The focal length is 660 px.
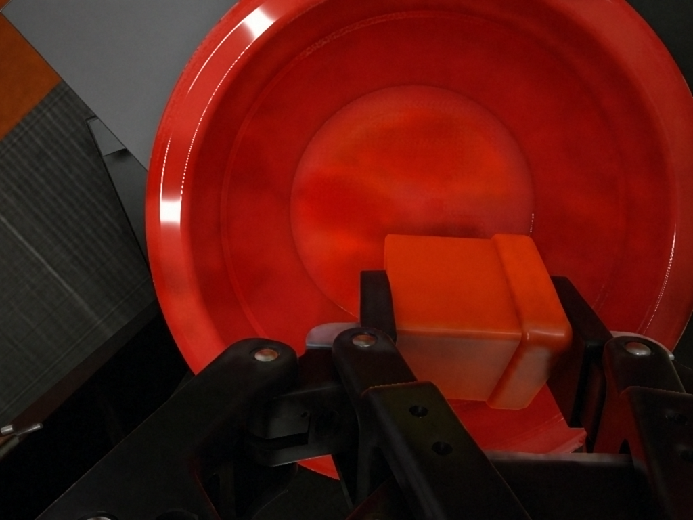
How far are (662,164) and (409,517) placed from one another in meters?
0.155

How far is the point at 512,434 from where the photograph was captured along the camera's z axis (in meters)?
0.215

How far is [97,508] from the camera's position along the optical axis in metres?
0.082

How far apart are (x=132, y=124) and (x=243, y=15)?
0.079 metres

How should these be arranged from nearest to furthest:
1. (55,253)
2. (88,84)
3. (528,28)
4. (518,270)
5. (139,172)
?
(518,270), (528,28), (88,84), (139,172), (55,253)

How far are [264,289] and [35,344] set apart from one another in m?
0.929

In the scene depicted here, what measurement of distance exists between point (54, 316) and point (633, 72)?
100.2 cm

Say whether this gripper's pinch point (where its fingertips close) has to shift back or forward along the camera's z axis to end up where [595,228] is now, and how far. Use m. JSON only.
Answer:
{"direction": "forward", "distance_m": 0.053}

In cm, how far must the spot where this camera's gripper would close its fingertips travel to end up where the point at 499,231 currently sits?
8.7

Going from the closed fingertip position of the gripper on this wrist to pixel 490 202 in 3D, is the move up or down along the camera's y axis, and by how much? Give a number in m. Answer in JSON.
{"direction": "up", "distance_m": 0.034}

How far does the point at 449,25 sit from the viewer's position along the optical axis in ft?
0.695

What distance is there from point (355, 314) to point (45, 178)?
2.858 feet

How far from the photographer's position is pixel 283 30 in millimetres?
194

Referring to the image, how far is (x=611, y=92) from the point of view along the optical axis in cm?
20.3

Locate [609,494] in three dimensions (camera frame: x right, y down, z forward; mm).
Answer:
(37, 33, 93)

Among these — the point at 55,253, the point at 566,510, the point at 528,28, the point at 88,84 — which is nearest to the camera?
the point at 566,510

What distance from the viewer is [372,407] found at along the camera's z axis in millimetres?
101

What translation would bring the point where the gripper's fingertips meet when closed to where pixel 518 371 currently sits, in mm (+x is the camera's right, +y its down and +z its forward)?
(10, 14, -22)

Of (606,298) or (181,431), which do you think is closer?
(181,431)

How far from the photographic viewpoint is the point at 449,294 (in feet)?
0.512

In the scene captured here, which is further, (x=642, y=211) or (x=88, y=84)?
(x=88, y=84)

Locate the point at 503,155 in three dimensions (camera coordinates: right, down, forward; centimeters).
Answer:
(5.9, -3.9, 24.9)

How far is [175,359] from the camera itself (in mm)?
768

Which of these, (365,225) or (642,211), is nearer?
(642,211)

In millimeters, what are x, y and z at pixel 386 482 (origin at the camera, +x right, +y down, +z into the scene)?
(6, 32, 96)

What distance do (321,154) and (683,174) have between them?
0.123 metres

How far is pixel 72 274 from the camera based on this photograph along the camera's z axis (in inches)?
39.94
